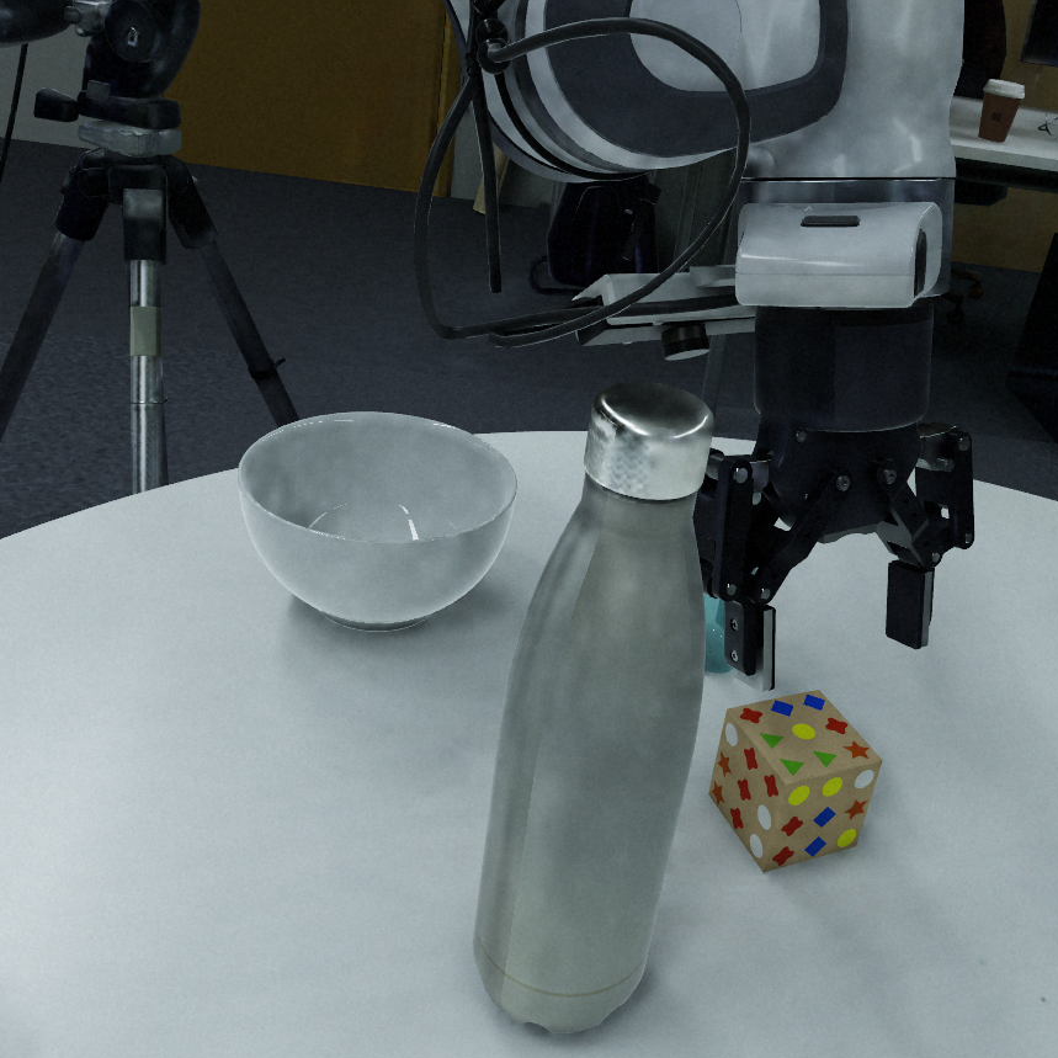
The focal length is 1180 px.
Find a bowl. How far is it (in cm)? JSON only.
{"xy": [447, 496], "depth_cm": 72.6}
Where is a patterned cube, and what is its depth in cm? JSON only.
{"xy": [780, 772], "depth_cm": 52.3}
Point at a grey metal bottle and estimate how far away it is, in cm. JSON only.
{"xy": [593, 681], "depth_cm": 37.4}
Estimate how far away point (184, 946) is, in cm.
46.1
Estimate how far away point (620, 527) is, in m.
0.364
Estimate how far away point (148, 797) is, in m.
0.527
